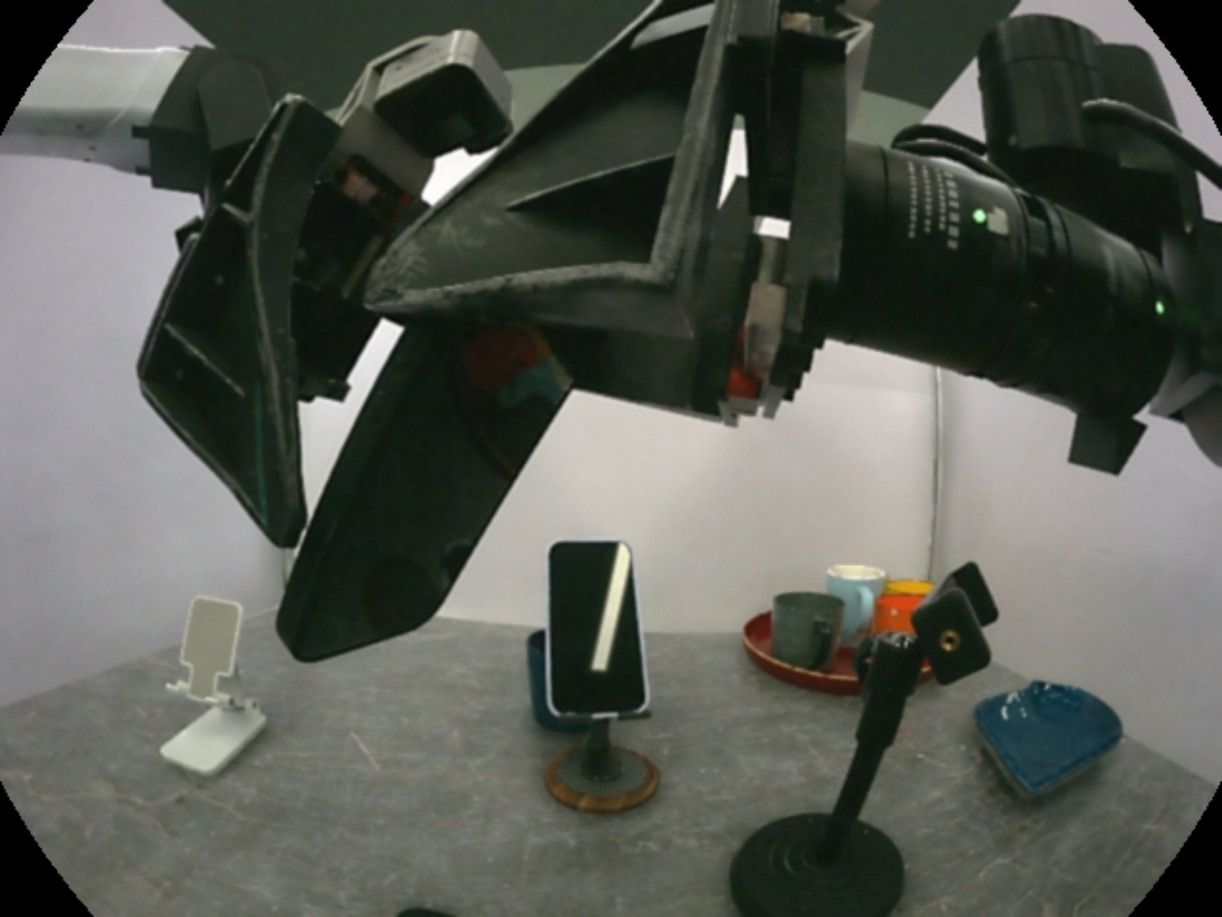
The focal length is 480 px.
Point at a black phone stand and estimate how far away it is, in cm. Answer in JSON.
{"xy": [844, 860], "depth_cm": 18.5}
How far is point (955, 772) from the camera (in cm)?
26.6
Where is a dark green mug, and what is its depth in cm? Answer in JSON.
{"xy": [795, 627], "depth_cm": 50.4}
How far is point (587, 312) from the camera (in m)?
0.074
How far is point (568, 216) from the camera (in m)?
0.081
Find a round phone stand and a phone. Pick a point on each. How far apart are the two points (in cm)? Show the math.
Round phone stand: at (577, 772), depth: about 32.1 cm
Phone: at (587, 681), depth: about 32.5 cm
Offset in the image plane: about 8.6 cm
Depth offset = 32.5 - 32.1 = 0.4 cm
Distance = sqrt(offset in the image plane^2 + depth offset^2) = sqrt(8.6^2 + 0.4^2) = 8.6 cm
